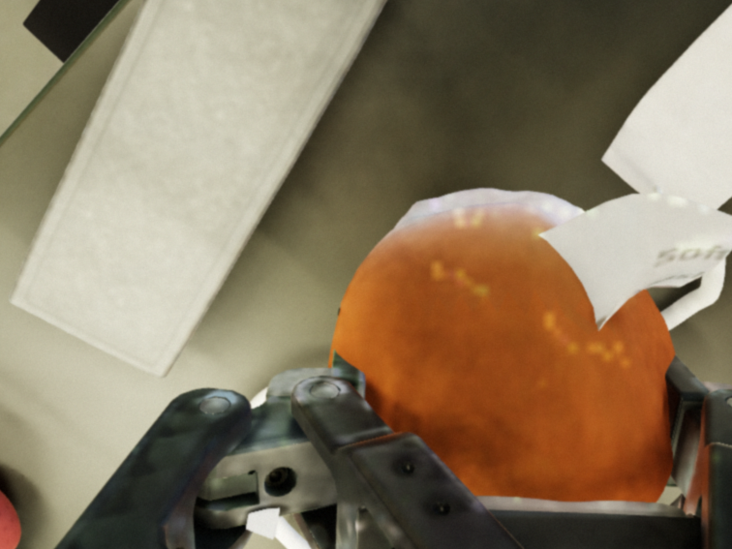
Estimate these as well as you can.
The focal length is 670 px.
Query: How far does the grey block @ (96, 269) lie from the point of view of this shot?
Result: 18.6cm.
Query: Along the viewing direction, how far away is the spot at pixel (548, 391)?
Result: 11.3cm.
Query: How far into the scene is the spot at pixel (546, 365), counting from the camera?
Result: 11.3cm.
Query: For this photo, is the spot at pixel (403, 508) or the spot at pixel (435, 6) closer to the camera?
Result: The spot at pixel (403, 508).
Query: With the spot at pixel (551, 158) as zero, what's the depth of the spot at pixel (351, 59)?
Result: -3.8cm.
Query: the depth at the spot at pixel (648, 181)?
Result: 16.2cm.
